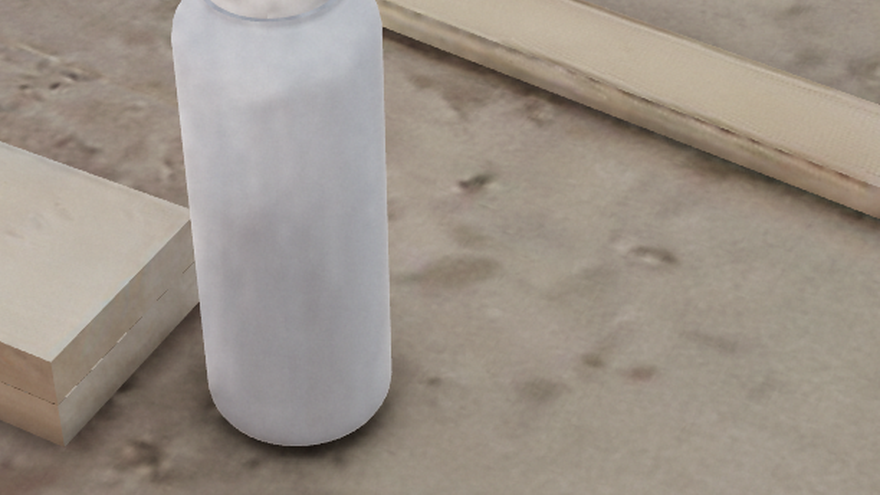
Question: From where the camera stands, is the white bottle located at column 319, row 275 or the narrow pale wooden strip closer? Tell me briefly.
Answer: That would be the white bottle.

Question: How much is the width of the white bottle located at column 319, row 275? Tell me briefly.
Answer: It measures about 5.4 cm.

